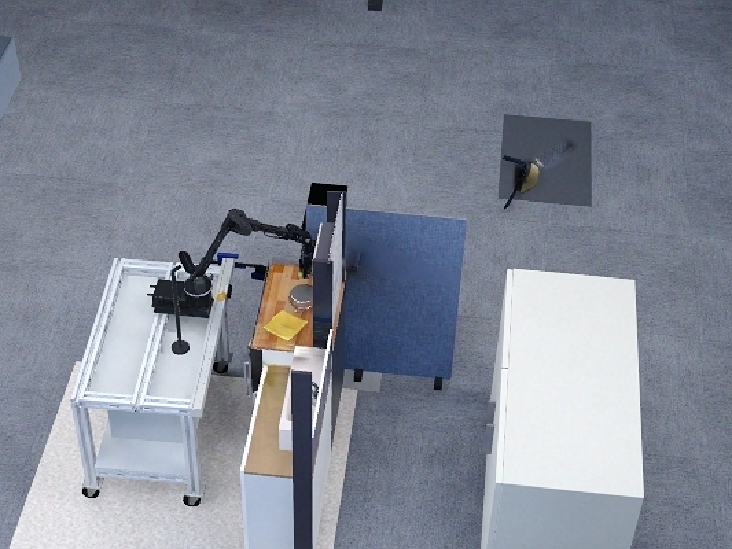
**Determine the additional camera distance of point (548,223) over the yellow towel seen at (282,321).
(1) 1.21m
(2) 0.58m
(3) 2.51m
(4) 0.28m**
1

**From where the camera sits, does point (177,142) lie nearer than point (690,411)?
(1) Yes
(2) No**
2

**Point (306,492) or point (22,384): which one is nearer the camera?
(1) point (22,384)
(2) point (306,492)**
2

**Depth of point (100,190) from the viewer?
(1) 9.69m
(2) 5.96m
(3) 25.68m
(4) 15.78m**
2

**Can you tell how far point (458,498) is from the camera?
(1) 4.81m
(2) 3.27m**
1

